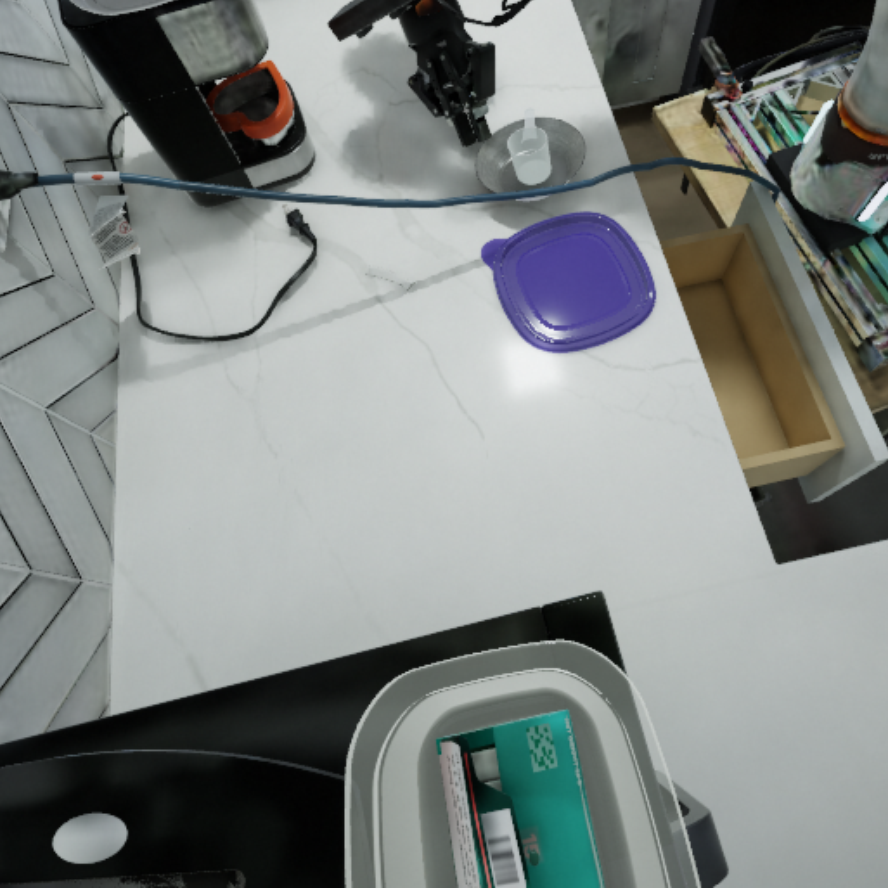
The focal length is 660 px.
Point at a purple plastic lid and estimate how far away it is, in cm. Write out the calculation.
Pixel: (604, 283)
Opposite edges: (503, 308), (642, 256)
Apparent span = sqrt((642 - 503)^2 + (308 - 256)^2) = 148 px
Physical span: about 17.1 cm
Distance from the camera = focal length * physical span / apparent span = 660 * 17.1 / 148 = 76.3 cm
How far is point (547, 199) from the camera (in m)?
0.81
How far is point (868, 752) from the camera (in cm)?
57.0
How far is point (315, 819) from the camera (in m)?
0.27
